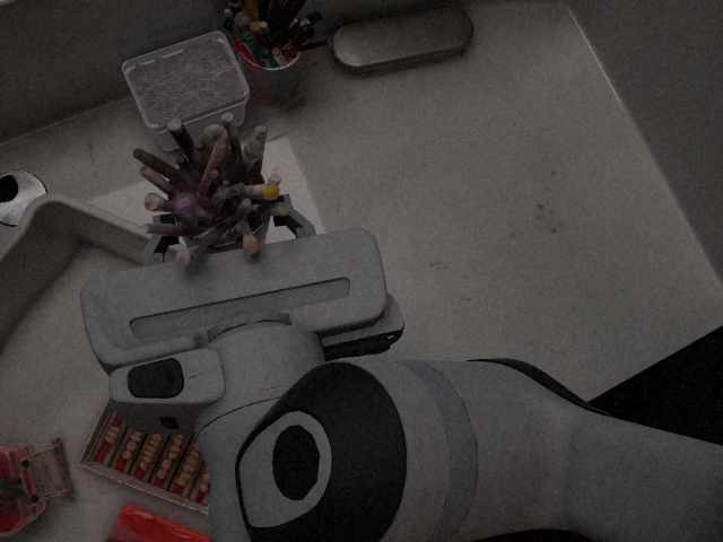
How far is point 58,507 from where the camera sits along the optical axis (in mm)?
609

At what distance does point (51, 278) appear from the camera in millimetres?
636

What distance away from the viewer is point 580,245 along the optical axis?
29.38 inches

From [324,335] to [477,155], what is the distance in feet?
1.323

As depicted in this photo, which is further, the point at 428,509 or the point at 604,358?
the point at 604,358

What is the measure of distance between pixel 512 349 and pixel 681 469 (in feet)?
1.448

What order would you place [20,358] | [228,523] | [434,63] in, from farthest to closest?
[434,63] > [20,358] > [228,523]

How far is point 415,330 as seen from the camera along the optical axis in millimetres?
698

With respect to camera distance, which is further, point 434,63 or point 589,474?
point 434,63

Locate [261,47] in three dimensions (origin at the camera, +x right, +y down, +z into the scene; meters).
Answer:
(-0.092, -0.206, 0.585)

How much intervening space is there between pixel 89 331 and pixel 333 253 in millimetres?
163

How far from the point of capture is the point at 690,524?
26.5 centimetres

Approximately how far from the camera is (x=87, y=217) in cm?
56.6

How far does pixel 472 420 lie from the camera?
29.8 centimetres

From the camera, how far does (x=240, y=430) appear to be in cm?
35.0

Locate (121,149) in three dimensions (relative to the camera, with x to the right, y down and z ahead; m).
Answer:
(-0.256, -0.130, 0.676)

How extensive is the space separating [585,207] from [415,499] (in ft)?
1.886
